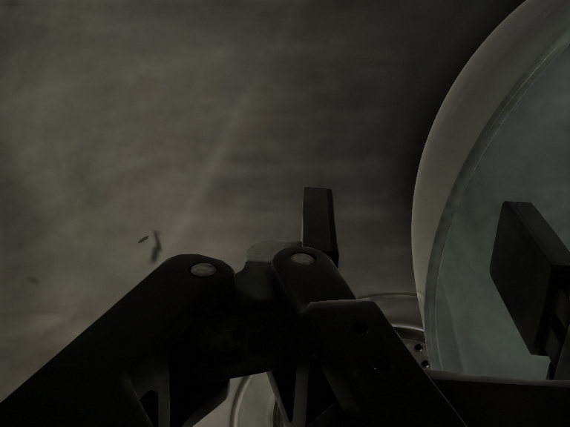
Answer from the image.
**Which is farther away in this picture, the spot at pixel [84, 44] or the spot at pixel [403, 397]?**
the spot at pixel [84, 44]

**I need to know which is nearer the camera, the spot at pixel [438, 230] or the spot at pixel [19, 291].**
the spot at pixel [438, 230]

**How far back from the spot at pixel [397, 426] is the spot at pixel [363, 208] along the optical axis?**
155 mm

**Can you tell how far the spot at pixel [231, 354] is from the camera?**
124 mm

